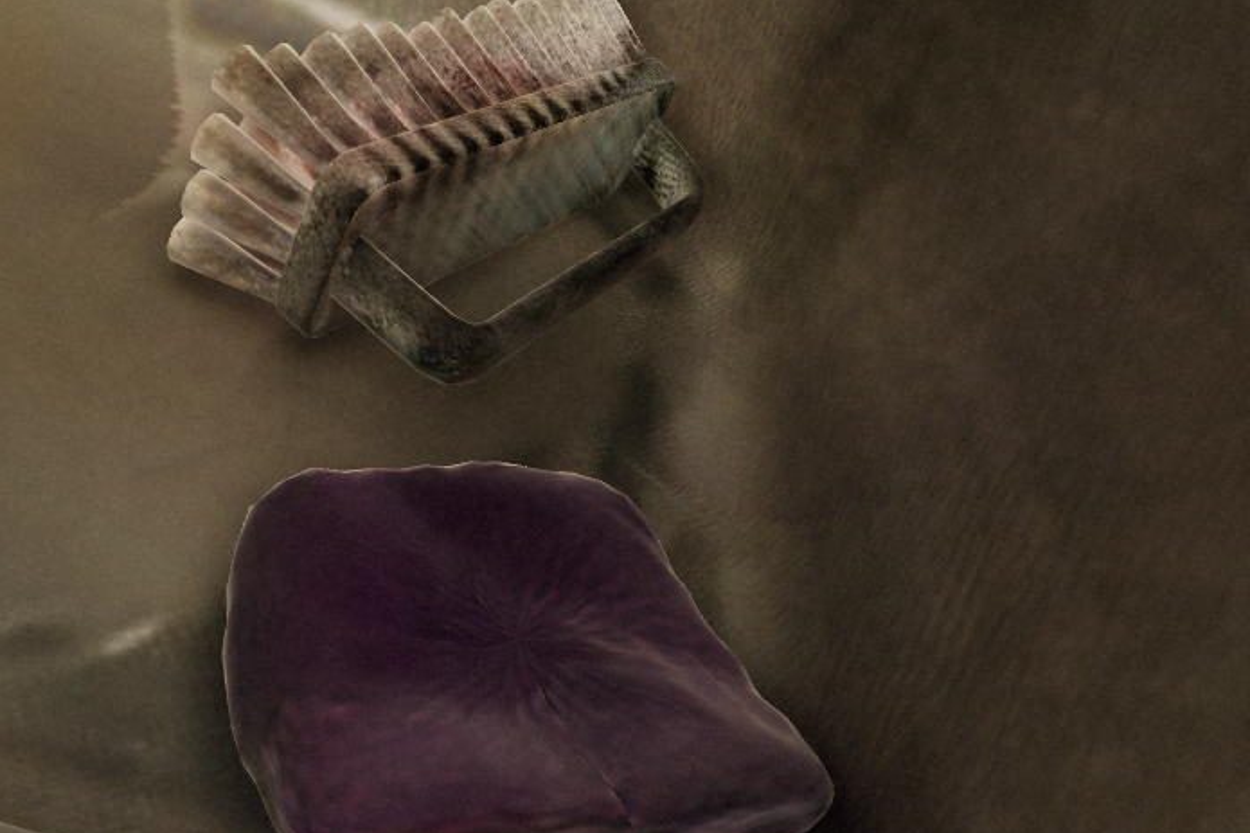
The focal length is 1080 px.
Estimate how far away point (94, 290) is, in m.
0.20
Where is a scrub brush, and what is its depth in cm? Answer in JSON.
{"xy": [495, 108], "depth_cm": 21.3}
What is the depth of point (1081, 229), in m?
0.13
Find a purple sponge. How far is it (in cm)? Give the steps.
Pixel: (389, 610)
Edges: (227, 691), (746, 671)
Span in the image = √((746 - 227)² + (691 - 671)²) = 519 px
Real span ≈ 6.7 cm
Depth = focal length × real span / span in the image = 1080 × 6.7 / 519 = 13.9 cm
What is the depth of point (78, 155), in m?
0.22
